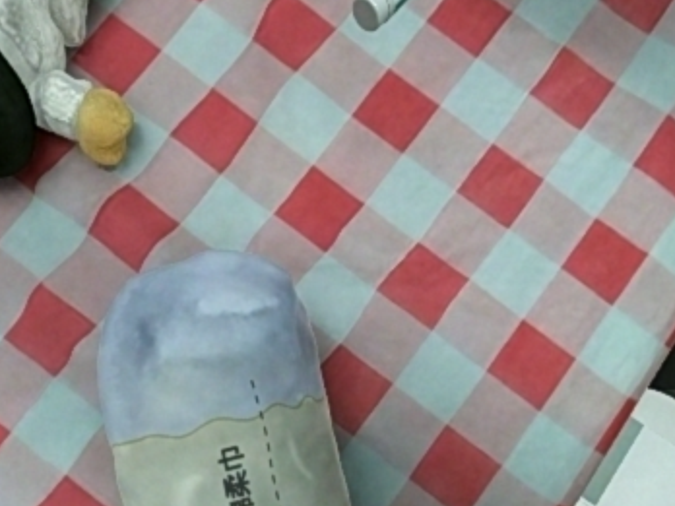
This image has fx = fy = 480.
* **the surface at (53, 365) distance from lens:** 25.5 cm
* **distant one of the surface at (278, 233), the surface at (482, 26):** the surface at (482, 26)
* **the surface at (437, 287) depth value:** 31.3 cm
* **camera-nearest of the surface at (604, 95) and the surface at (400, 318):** the surface at (400, 318)
